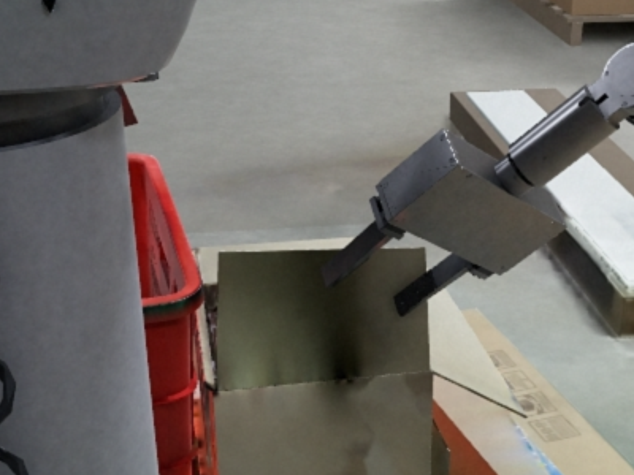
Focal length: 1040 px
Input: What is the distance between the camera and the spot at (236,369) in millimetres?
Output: roughly 1029 millimeters
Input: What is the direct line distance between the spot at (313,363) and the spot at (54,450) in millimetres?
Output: roughly 468 millimeters
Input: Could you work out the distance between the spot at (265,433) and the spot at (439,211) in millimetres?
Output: roughly 316 millimeters
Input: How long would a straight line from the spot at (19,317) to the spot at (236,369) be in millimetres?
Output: roughly 489 millimeters
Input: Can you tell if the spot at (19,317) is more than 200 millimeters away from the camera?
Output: yes
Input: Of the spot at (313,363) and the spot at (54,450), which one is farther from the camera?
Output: the spot at (313,363)
